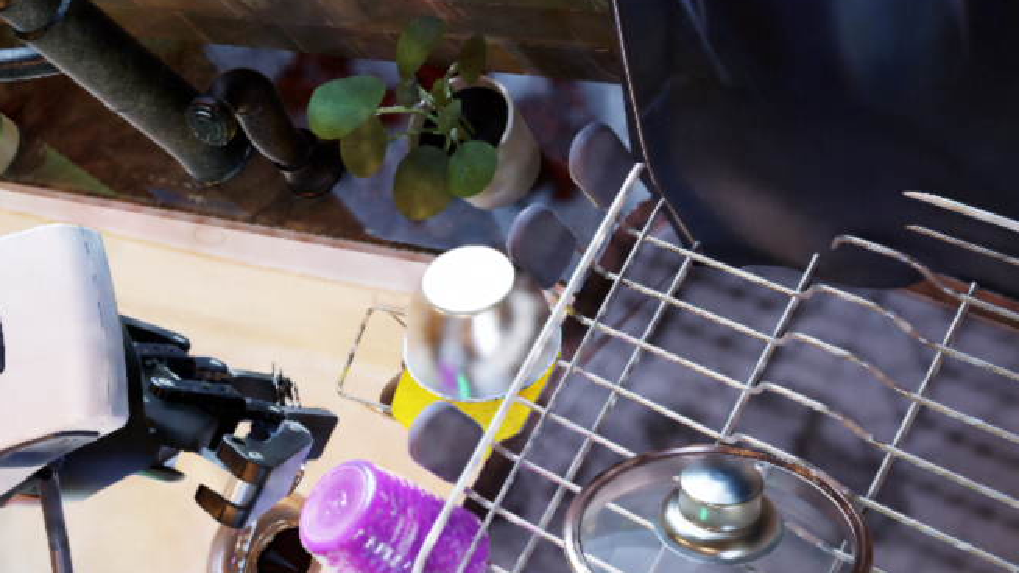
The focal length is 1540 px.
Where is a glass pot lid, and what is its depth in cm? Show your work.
Pixel: (736, 533)
Edge pixels: (564, 548), (874, 548)
Apparent span = 874 − 564 = 310 px
Actual span ≈ 15.4 cm
Depth = focal length × actual span / apparent span = 1540 × 15.4 / 310 = 76.5 cm
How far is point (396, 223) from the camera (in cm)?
106.1
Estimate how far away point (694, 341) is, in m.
0.922
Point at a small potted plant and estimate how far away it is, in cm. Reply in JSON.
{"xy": [477, 150], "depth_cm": 93.3}
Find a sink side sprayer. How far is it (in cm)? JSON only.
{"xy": [281, 140], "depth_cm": 105.1}
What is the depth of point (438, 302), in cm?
83.1
